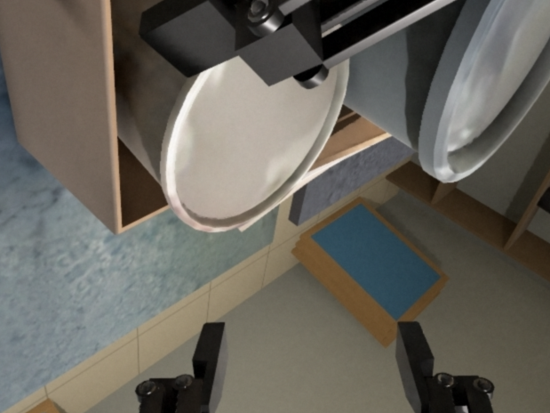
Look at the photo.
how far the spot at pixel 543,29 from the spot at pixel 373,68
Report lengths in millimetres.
148
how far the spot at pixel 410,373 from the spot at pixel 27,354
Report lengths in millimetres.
398
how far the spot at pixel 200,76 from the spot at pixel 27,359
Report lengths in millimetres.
361
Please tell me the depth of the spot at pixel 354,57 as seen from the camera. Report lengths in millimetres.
285
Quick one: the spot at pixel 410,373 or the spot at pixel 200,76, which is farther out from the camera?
spot at pixel 200,76
